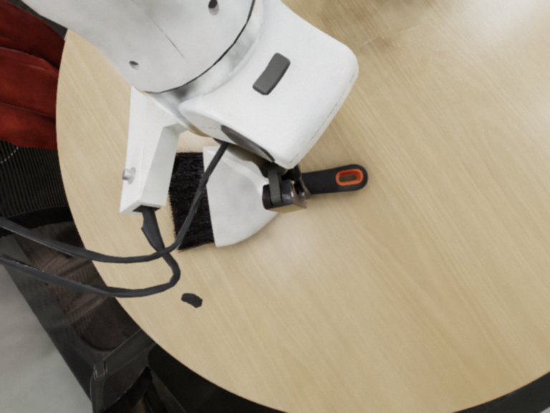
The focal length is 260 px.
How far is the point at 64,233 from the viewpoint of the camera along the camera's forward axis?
48.11 inches

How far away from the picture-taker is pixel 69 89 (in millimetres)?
422

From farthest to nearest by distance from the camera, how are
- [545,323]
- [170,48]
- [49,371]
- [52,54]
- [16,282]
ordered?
1. [16,282]
2. [49,371]
3. [52,54]
4. [545,323]
5. [170,48]

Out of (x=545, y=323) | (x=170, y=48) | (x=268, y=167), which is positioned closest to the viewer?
(x=170, y=48)

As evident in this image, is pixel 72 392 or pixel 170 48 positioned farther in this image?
pixel 72 392

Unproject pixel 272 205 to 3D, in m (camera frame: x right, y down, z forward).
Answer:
(-0.002, -0.001, 0.233)

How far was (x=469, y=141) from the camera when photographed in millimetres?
361

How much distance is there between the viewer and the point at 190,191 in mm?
378

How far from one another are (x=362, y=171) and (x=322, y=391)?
0.324m

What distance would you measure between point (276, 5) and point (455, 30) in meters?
0.370

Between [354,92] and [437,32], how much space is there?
0.456 feet

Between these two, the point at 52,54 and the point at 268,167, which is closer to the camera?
the point at 268,167

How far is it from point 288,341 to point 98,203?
36.7 centimetres

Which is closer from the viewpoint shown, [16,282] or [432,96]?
[432,96]

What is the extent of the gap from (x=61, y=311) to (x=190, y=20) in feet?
5.170

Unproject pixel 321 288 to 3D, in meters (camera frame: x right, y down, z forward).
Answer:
(0.068, 0.120, 0.383)

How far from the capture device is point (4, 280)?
1.103m

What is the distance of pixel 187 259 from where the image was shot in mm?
403

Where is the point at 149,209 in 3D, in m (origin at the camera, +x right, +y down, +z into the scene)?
(-0.091, 0.002, 0.188)

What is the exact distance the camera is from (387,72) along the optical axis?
372 mm

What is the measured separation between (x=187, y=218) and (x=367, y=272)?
282mm

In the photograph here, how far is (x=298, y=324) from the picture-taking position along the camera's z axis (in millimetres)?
386

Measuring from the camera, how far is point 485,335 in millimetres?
360
